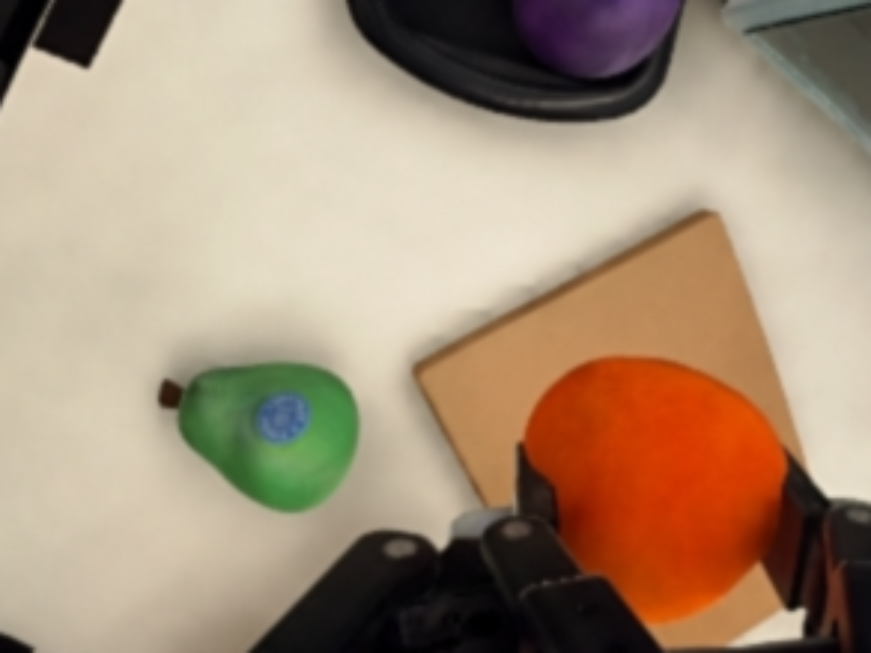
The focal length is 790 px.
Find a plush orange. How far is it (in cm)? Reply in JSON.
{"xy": [639, 457], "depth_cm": 13.8}
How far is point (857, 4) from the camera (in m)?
0.266
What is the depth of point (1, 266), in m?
0.316
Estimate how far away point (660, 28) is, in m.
0.309
